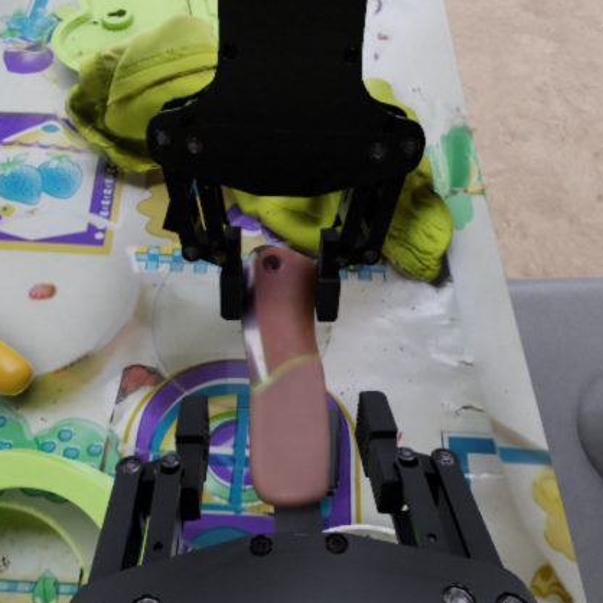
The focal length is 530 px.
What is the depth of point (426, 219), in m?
0.373
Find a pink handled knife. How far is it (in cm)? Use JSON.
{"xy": [287, 357], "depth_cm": 20.3}
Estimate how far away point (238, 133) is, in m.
0.169
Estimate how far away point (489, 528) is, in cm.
30.2
